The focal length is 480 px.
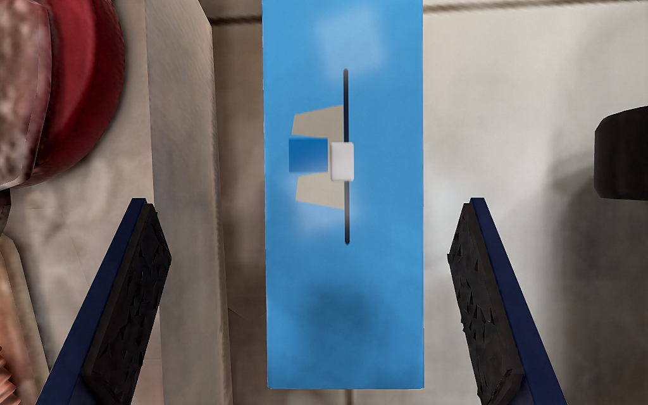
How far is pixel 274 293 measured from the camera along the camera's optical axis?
0.17 metres

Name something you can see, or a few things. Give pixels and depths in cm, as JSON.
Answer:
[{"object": "light blue box", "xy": [314, 192], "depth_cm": 17.0}]

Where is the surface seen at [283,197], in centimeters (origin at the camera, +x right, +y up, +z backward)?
(-1.4, 0.2, -17.1)

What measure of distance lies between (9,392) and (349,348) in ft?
0.43

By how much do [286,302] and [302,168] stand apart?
0.05m

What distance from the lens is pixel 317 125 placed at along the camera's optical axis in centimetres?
16.9

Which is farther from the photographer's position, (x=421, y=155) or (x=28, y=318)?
(x=28, y=318)

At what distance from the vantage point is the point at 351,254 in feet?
0.56

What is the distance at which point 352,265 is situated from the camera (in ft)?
0.56

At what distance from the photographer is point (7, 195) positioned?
16.1 cm

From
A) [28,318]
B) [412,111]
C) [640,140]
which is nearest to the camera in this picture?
[412,111]

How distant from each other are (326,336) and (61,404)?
0.308ft

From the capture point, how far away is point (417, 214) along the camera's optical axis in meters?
0.17

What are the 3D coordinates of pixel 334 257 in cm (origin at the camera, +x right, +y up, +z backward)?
(0.4, -2.0, -17.1)

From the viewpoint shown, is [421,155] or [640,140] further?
[640,140]

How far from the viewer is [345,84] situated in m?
0.17

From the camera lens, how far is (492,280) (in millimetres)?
116

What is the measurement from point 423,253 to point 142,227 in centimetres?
9.4
